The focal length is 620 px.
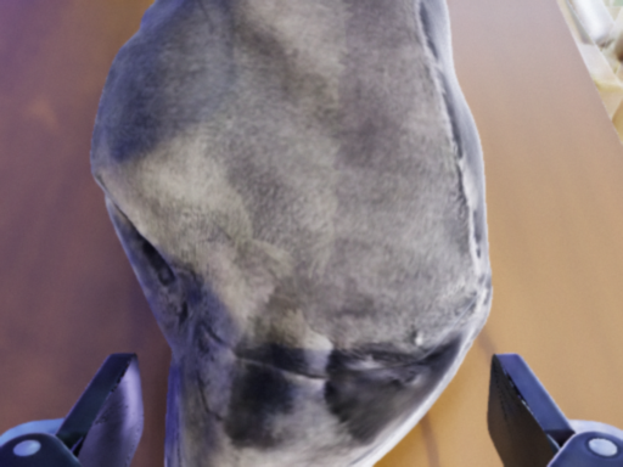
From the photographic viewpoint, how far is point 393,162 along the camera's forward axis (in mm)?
139

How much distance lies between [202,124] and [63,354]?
0.394ft

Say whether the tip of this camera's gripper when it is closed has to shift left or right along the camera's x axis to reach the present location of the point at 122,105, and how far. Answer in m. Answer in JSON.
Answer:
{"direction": "left", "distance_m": 0.046}

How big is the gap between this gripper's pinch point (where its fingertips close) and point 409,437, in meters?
0.056

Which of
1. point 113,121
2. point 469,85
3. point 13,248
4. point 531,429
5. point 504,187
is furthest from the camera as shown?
point 469,85

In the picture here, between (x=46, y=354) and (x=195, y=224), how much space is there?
0.114m

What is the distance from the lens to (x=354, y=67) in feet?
0.483

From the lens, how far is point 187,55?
0.151 m

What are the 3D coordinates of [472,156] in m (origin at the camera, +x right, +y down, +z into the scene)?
(0.040, -0.019, 0.153)

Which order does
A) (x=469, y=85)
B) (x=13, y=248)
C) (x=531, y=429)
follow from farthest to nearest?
(x=469, y=85)
(x=13, y=248)
(x=531, y=429)

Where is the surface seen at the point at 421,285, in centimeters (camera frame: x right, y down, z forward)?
(2.4, 1.1, 13.7)

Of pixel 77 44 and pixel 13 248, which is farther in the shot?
pixel 77 44

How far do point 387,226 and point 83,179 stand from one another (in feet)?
0.595

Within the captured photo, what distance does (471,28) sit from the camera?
0.348 meters

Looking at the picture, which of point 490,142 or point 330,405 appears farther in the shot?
point 490,142

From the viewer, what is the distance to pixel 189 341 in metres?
0.147

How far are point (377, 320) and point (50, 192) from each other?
18.7cm

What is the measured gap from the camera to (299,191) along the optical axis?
0.442 ft

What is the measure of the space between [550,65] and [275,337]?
260mm

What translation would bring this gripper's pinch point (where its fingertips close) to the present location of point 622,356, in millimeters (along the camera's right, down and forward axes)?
(110, 9, 53)

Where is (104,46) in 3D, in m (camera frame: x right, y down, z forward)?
(-0.111, -0.100, 0.333)

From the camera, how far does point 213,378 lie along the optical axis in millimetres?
137

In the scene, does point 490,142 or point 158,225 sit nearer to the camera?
point 158,225

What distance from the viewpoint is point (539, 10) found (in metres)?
0.361

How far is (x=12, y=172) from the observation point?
0.274 m

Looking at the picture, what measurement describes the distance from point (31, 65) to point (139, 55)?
0.661ft

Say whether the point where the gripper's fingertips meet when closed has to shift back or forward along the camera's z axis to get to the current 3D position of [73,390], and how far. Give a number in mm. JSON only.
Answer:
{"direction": "forward", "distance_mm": 43}
